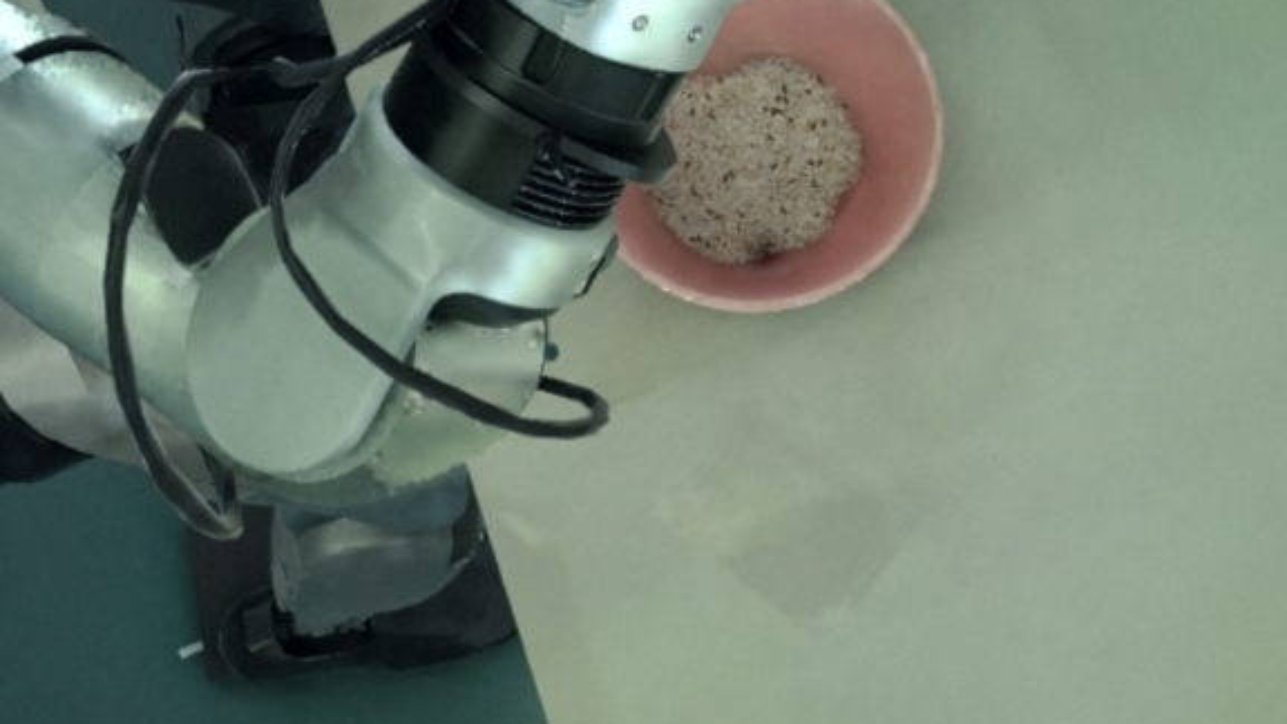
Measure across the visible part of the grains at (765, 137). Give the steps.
Actual size: about 8.0 cm
Endpoints: (697, 252), (807, 69)
Size in pixels = sqrt((807 - 697)^2 + (252 - 69)^2) = 214 px
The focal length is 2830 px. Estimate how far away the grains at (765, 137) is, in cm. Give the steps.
Distance = focal length * actual size / size in pixels = 2830 * 8.0 / 214 = 105.8 cm
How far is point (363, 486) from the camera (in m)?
0.659
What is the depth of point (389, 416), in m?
0.642
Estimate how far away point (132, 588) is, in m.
1.807
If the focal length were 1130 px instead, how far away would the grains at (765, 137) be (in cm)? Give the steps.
Distance = focal length * actual size / size in pixels = 1130 * 8.0 / 214 = 42.2 cm
